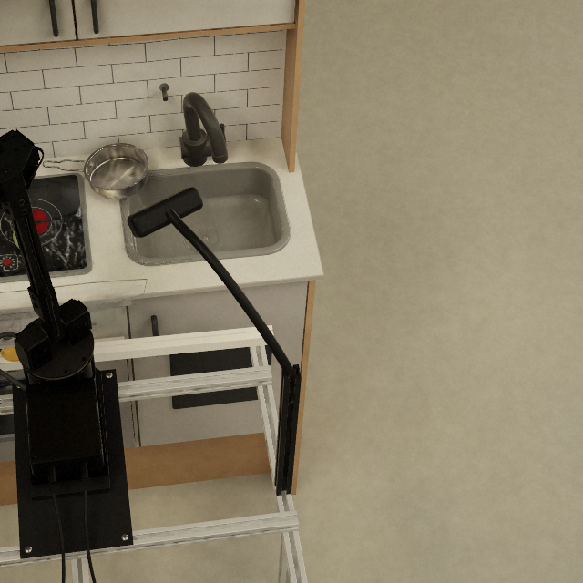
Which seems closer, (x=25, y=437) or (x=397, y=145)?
(x=25, y=437)

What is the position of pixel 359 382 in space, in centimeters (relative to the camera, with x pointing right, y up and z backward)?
(13.4, -17.9, -267.3)

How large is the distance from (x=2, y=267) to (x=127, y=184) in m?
0.232

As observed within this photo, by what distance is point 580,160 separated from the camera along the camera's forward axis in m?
3.052

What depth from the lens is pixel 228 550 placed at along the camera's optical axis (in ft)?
8.021

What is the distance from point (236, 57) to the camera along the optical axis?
1979 millimetres

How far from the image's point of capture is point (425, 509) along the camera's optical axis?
2511mm

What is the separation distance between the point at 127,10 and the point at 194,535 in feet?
2.264

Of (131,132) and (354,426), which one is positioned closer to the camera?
(131,132)

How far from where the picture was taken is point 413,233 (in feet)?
9.529

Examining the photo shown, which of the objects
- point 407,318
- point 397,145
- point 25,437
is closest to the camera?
point 25,437

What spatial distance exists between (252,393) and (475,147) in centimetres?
109.7

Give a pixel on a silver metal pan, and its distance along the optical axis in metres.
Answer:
[121,161], 2.079 metres

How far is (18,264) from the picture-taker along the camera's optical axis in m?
1.953

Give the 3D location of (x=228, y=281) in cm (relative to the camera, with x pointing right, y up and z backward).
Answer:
(-7.1, 1.1, -151.9)

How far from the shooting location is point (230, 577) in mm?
2414

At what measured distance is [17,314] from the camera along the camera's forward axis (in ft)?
6.368

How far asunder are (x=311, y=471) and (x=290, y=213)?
68.6 centimetres
